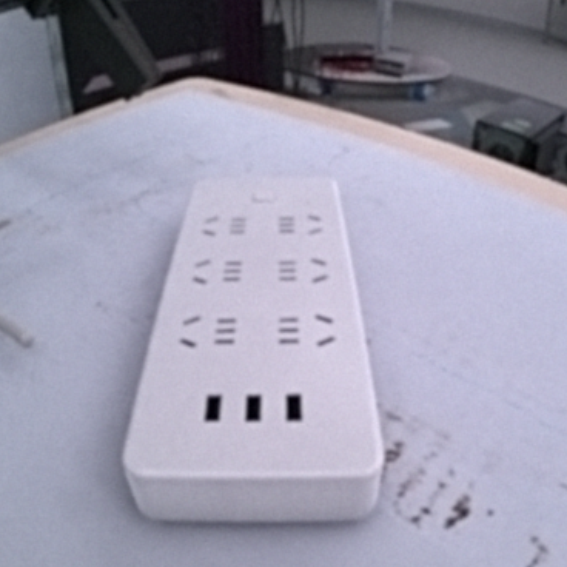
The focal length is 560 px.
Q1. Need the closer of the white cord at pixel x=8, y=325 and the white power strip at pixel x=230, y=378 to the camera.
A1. The white power strip.

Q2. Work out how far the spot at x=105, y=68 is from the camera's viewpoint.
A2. Approx. 31.4 cm.

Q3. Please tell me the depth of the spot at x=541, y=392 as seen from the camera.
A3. Approx. 23.2 cm.

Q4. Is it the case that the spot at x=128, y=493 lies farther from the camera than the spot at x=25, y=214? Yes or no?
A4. No.

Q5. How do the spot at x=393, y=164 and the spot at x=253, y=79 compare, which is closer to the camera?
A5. The spot at x=393, y=164.

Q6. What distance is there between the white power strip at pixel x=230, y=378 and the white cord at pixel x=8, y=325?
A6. Approx. 12.4 cm.

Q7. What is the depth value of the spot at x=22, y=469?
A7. Approx. 20.0 cm.

